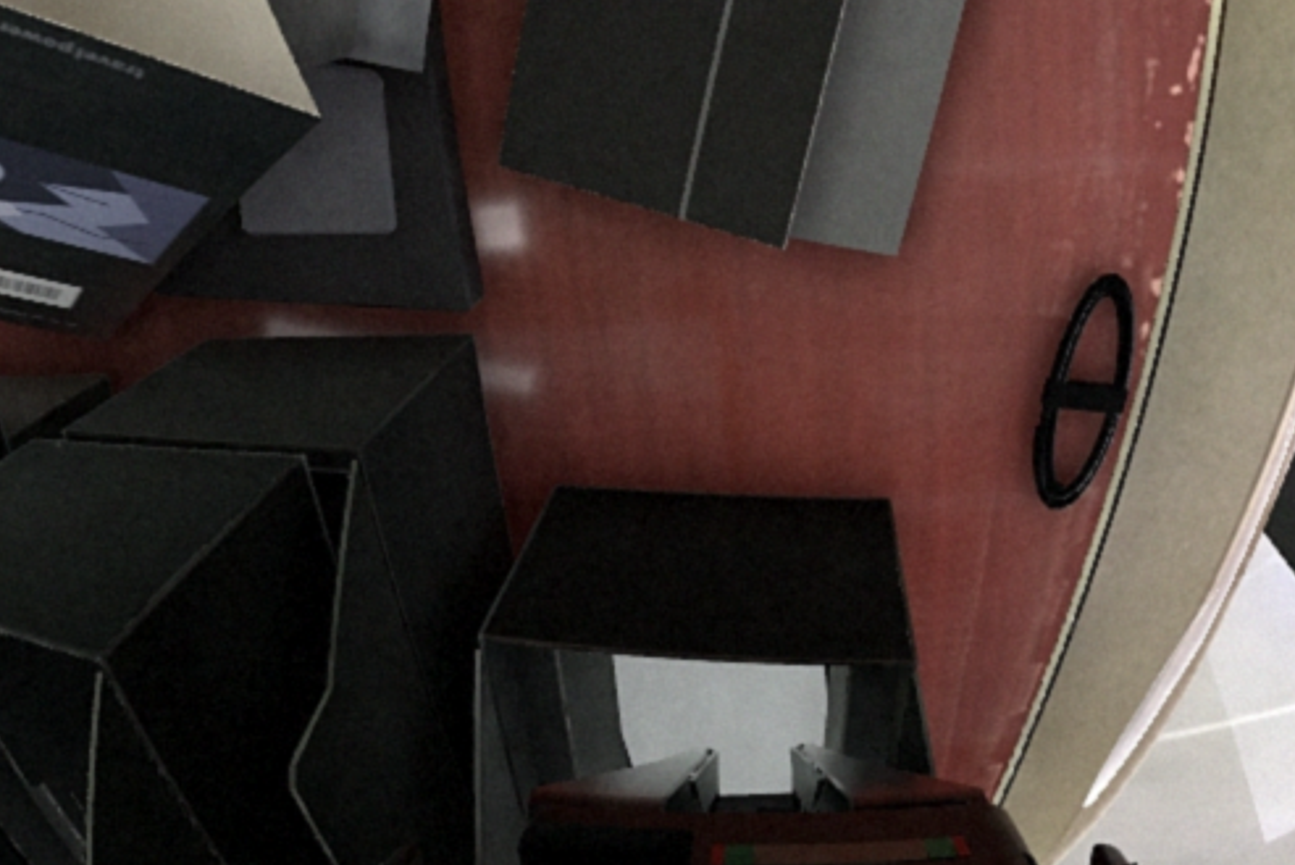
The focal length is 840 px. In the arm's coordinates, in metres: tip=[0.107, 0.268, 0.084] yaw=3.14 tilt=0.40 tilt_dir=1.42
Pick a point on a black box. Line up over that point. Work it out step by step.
Black box: pixel (642, 553)
Going straight down, the gripper lands at: (770, 610)
Gap right in the image ~ -0.031 m
Gap up in the image ~ 0.039 m
Image right, in the arm's axes = (cos(yaw), sin(yaw)) = (cos(3.14), sin(3.14)) = (-1.000, 0.002)
Image up, in the arm's axes = (-sin(yaw), cos(yaw)) = (-0.002, -1.000)
Move = gap right * image right + gap up * image up = -0.031 * (-1.000, 0.002) + 0.039 * (-0.002, -1.000) = (0.031, -0.039) m
Goal = tip + move = (0.107, 0.268) + (0.031, -0.039) = (0.138, 0.229) m
Distance to move = sqrt(0.031**2 + (-0.039)**2) = 0.050 m
Lined up before the move (within 0.02 m)? 0.050 >= 0.02, so no
